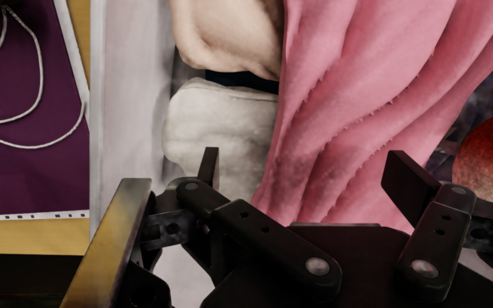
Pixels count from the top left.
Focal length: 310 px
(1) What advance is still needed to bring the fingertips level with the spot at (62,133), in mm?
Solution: 128
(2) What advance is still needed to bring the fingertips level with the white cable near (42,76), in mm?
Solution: 126
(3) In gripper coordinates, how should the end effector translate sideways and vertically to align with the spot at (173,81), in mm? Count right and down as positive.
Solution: (-96, -15)
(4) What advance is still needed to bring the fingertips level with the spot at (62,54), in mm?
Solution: 128
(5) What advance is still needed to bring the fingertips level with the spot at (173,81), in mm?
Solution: 133
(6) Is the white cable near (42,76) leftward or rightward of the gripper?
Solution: left
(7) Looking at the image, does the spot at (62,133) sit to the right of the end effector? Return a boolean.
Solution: false
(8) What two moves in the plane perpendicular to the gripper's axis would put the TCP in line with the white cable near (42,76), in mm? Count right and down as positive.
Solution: (-212, -21)
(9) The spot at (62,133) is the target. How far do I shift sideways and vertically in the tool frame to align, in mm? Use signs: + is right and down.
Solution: (-210, 35)
